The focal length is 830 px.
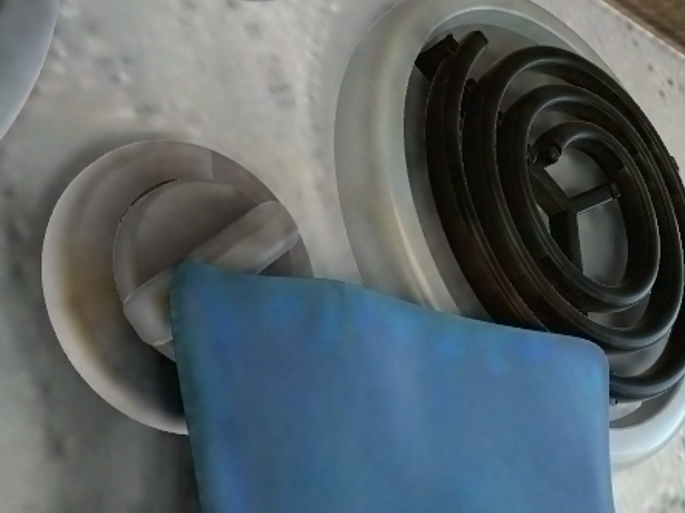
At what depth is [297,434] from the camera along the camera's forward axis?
125 mm

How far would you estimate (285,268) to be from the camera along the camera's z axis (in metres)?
0.151

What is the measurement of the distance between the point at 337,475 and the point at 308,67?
9.8 cm

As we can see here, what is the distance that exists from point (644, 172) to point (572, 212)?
35 mm

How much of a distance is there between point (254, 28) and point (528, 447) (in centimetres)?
10.5

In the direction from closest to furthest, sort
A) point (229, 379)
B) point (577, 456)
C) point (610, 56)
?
point (229, 379), point (577, 456), point (610, 56)

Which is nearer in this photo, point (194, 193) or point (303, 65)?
point (194, 193)

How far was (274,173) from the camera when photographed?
17.1 centimetres

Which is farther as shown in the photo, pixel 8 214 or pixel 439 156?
pixel 439 156

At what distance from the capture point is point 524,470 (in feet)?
0.522

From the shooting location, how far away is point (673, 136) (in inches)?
11.59

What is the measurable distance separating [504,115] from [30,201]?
120 mm

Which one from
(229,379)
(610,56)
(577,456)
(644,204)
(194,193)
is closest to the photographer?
(229,379)

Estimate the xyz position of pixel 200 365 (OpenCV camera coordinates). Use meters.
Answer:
(-0.021, 0.016, 0.119)

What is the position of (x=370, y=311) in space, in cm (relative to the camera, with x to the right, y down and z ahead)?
(0.5, 1.0, 14.7)

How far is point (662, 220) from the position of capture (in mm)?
234

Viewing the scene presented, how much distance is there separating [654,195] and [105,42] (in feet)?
0.512

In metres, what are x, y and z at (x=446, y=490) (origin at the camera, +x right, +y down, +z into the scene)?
(0.018, 0.042, 0.149)

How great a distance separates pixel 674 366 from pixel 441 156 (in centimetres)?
8.4

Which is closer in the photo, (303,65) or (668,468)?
(303,65)

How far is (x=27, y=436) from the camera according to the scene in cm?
12.2

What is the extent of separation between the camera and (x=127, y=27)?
0.159m

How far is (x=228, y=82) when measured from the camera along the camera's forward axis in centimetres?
17.1
